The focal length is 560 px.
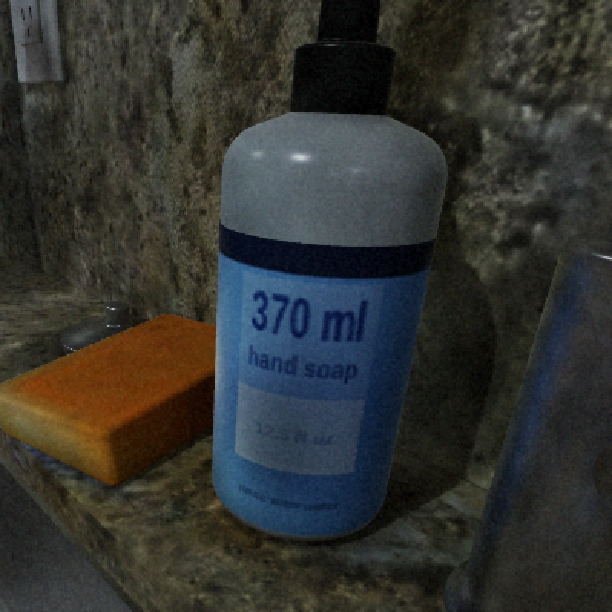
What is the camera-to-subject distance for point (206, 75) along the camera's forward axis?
29.0 centimetres

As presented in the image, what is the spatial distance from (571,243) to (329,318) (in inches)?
2.21

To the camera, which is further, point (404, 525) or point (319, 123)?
point (404, 525)

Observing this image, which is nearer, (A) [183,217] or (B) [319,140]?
(B) [319,140]

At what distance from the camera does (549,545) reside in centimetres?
13.0

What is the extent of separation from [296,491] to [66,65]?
341 millimetres

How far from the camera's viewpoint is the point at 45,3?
14.66 inches

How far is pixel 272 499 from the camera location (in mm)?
170

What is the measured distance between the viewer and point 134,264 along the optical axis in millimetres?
366

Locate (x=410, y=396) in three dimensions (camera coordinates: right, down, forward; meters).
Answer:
(0.042, 0.039, 0.237)

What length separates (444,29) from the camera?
0.21 metres

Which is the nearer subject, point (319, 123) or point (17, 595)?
point (319, 123)

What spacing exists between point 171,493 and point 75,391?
0.197 feet

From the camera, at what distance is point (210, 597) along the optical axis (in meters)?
0.15

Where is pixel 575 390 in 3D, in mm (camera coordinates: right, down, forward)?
(55, 19, 123)

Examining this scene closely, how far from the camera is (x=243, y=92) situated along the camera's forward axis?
0.28 m

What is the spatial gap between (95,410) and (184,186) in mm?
155
